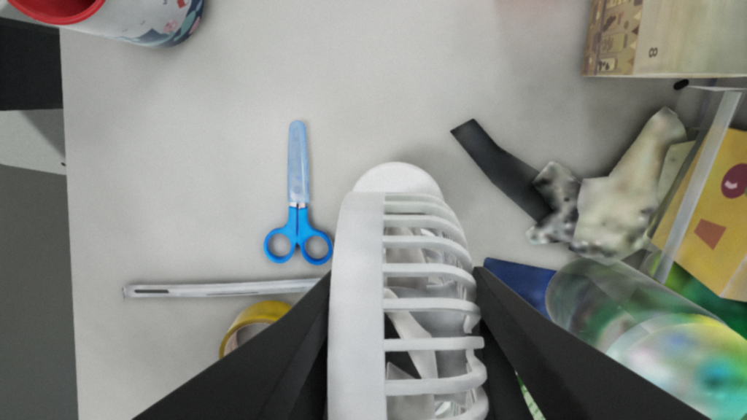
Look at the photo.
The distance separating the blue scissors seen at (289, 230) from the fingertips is 23 centimeters.
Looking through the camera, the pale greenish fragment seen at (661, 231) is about 28 centimeters away.
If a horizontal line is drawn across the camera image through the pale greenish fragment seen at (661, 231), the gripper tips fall below it.
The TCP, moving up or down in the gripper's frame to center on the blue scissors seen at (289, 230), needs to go 11 centimeters down.
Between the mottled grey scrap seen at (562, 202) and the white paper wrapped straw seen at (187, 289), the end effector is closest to the mottled grey scrap.
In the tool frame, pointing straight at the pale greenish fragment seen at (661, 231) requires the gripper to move down.
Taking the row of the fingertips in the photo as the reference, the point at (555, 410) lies below it.
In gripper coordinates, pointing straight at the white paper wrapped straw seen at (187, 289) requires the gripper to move down.
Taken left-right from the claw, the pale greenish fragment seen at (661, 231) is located 19 centimeters right.
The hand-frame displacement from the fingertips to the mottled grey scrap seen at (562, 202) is 13 centimeters right, 8 centimeters down and 19 centimeters forward.
